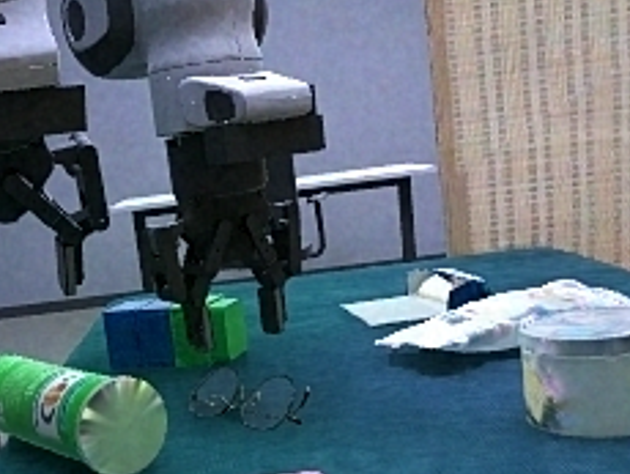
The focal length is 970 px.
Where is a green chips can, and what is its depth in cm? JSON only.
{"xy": [53, 406], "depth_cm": 69.9}
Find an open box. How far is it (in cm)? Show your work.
Pixel: (475, 286)
Endpoints: (353, 317), (475, 276)
Size in the image = √((475 - 353)² + (317 - 276)²) = 129 px
True size ≈ 14.6 cm
Depth = focal length · true size / size in the image = 970 · 14.6 / 129 = 109.8 cm
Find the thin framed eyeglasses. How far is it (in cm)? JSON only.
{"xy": [269, 395], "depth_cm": 76.4}
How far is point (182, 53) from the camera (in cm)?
69.7
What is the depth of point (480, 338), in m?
0.856
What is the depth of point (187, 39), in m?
0.695
